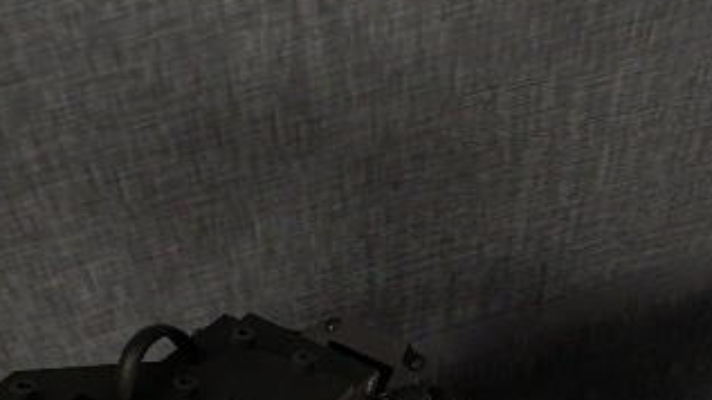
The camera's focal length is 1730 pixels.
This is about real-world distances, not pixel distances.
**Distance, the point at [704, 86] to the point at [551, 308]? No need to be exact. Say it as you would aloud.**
Fifteen centimetres.

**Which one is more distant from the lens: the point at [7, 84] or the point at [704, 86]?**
The point at [704, 86].

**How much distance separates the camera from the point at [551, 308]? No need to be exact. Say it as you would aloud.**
Sixty-six centimetres.

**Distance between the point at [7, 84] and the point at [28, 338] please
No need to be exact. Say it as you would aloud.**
Fifteen centimetres.

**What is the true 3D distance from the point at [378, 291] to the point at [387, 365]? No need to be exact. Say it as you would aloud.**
Twenty-two centimetres.

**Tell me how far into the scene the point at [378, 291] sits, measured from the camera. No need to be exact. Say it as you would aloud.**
Sixty centimetres.

